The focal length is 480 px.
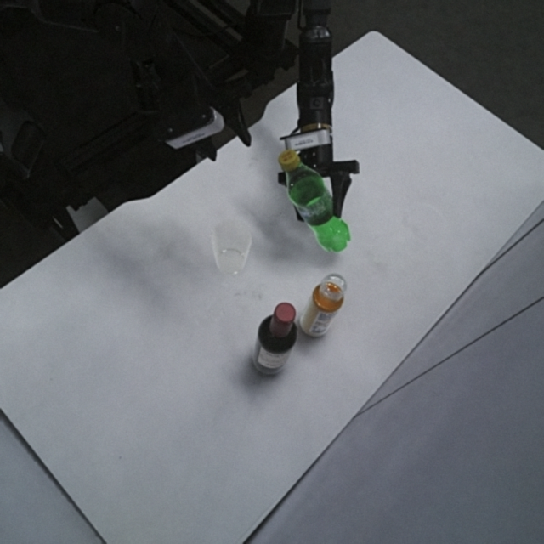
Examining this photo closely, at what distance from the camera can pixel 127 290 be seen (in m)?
0.885

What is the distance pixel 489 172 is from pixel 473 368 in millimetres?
874

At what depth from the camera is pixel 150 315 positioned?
2.849 ft

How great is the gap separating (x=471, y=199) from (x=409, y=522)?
3.094ft

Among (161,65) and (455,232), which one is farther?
(455,232)

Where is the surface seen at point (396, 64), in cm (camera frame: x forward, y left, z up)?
(120.7, -31.3, 52.3)

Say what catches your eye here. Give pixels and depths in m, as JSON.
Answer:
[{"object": "green soda bottle", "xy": [324, 225], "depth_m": 0.827}, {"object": "wine bottle", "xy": [281, 337], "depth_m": 0.697}, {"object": "transparent cup", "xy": [235, 250], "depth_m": 0.937}, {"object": "orange juice bottle", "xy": [316, 320], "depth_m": 0.806}]

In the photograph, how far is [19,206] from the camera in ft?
2.982

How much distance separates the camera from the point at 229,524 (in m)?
0.739

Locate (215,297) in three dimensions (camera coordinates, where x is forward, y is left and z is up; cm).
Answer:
(89.6, 10.6, -4.7)

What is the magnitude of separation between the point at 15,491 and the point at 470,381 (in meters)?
0.556

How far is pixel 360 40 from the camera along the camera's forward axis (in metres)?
1.231

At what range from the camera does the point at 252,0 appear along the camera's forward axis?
102.4 cm

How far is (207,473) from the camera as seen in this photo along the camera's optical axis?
76.7cm

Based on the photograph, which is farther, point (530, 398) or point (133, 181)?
point (133, 181)

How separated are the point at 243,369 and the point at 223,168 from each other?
43.3 centimetres

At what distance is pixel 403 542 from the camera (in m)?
0.216

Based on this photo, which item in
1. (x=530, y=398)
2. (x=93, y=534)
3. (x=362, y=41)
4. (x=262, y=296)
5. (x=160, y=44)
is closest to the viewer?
(x=530, y=398)
